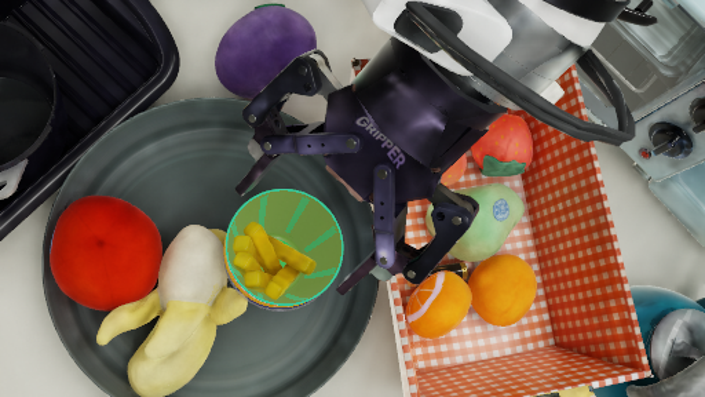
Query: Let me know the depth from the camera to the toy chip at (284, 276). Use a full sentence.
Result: The picture puts the toy chip at (284, 276) at a depth of 54 centimetres.
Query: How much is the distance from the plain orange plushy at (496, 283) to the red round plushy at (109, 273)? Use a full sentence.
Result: The real-world distance between the plain orange plushy at (496, 283) and the red round plushy at (109, 273) is approximately 29 centimetres.
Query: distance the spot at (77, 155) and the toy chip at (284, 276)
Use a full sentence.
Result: In the real scene, the spot at (77, 155) and the toy chip at (284, 276) are separated by 18 centimetres, point to point.
